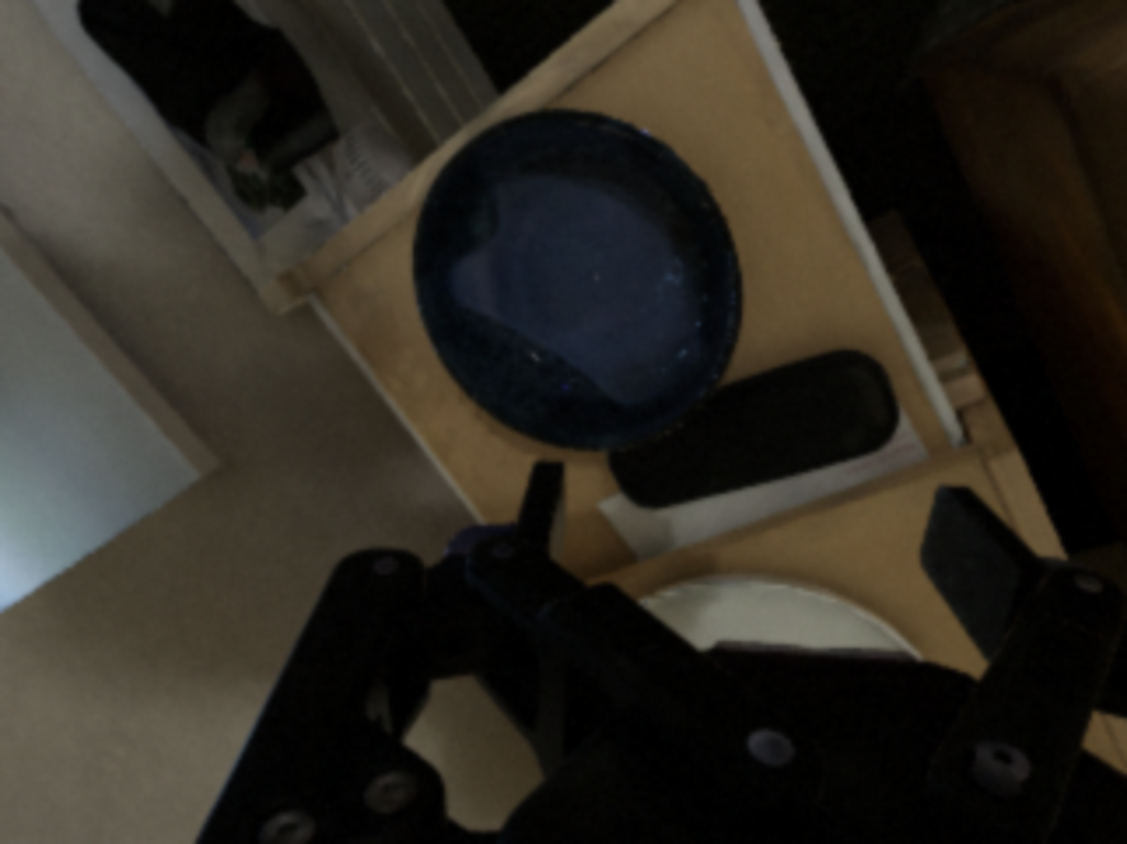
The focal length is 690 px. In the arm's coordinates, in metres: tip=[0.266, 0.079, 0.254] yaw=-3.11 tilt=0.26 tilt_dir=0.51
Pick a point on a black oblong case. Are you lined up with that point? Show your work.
Black oblong case: at (806, 411)
Spot straight below the gripper: (788, 247)
Error right in the image ≈ 0.026 m
Error up in the image ≈ -0.083 m
Image right, in the arm's axes = (cos(yaw), sin(yaw)) = (cos(-3.11), sin(-3.11)) = (-1.000, -0.032)
Image up, in the arm's axes = (-sin(yaw), cos(yaw)) = (0.032, -1.000)
Move = error right × image right + error up × image up = 0.026 × (-1.000, -0.032) + (-0.083) × (0.032, -1.000) = (-0.029, 0.082) m
Goal = tip + move = (0.266, 0.079) + (-0.029, 0.082) = (0.237, 0.161) m
Length of the move = √((-0.029)² + 0.082²) = 0.087 m
Lined up (within 0.02 m)? 0.087 ≥ 0.02, so no
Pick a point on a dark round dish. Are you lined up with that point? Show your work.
Dark round dish: at (572, 271)
Spot straight below the gripper: (788, 247)
Error right in the image ≈ -0.126 m
Error up in the image ≈ -0.025 m
Image right, in the arm's axes = (cos(yaw), sin(yaw)) = (cos(-3.11), sin(-3.11)) = (-1.000, -0.032)
Image up, in the arm's axes = (-sin(yaw), cos(yaw)) = (0.032, -1.000)
Move = error right × image right + error up × image up = -0.126 × (-1.000, -0.032) + (-0.025) × (0.032, -1.000) = (0.125, 0.029) m
Goal = tip + move = (0.266, 0.079) + (0.125, 0.029) = (0.391, 0.108) m
Length of the move = √(0.125² + 0.029²) = 0.128 m
Lined up (within 0.02 m)? 0.128 ≥ 0.02, so no
